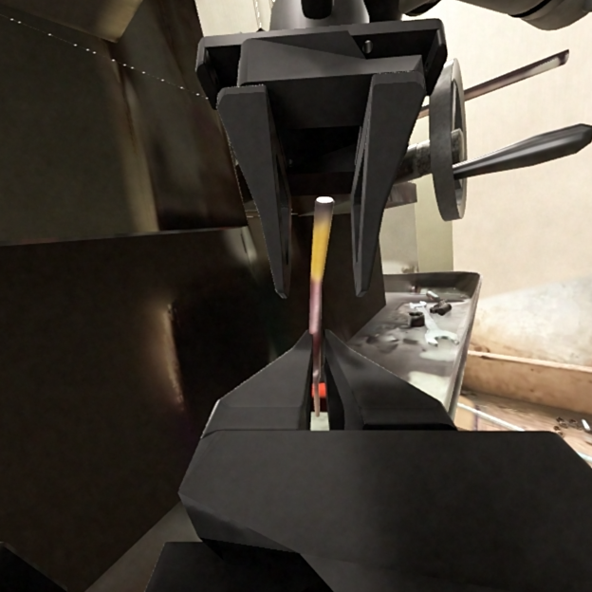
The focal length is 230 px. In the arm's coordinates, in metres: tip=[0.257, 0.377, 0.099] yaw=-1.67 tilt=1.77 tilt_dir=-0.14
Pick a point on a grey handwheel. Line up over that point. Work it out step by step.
Grey handwheel: pixel (434, 157)
Spot straight below the gripper: (349, 504)
Error right in the image: about 0.117 m
Error up in the image: about 0.092 m
Image right, in the arm's axes = (cos(yaw), sin(yaw)) = (cos(-1.67), sin(-1.67)) = (-0.099, -0.995)
Image up, in the arm's axes = (-sin(yaw), cos(yaw)) = (0.995, -0.099)
Move = error right * image right + error up * image up = 0.117 * (-0.099, -0.995) + 0.092 * (0.995, -0.099) = (0.080, -0.126) m
Target = tip + move = (0.257, 0.377) + (0.080, -0.126) = (0.337, 0.251) m
Distance to move = sqrt(0.080^2 + (-0.126)^2) = 0.149 m
Already lined up (within 0.02 m)? 0.149 >= 0.02, so no
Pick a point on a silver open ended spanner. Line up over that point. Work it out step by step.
Silver open ended spanner: pixel (432, 333)
Spot straight below the gripper: (349, 504)
Error right in the image: about 0.161 m
Error up in the image: about 0.203 m
Image right, in the arm's axes = (cos(yaw), sin(yaw)) = (cos(-1.67), sin(-1.67)) = (-0.099, -0.995)
Image up, in the arm's axes = (-sin(yaw), cos(yaw)) = (0.995, -0.099)
Move = error right * image right + error up * image up = 0.161 * (-0.099, -0.995) + 0.203 * (0.995, -0.099) = (0.186, -0.180) m
Target = tip + move = (0.257, 0.377) + (0.186, -0.180) = (0.443, 0.197) m
Distance to move = sqrt(0.186^2 + (-0.180)^2) = 0.259 m
Already lined up (within 0.02 m)? 0.259 >= 0.02, so no
